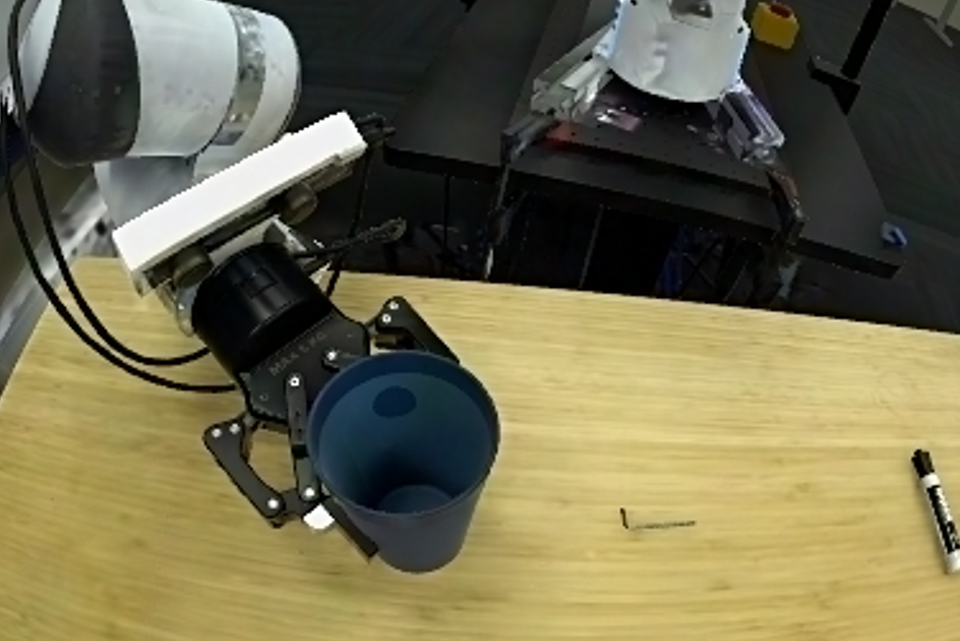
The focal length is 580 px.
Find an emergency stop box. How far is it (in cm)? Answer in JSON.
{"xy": [777, 29], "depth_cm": 86.7}
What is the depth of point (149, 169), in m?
0.281
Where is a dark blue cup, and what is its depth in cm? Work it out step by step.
Location: (376, 412)
Edge pixels: (348, 365), (470, 520)
Size in the image = sqrt((470 - 348)^2 + (520 - 365)^2) = 197 px
Physical size: about 9.2 cm
Distance = focal length * physical size / size in the image = 580 * 9.2 / 197 = 27.1 cm
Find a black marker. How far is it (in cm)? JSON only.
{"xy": [930, 486], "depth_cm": 44.6}
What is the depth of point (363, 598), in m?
0.344
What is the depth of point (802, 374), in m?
0.523
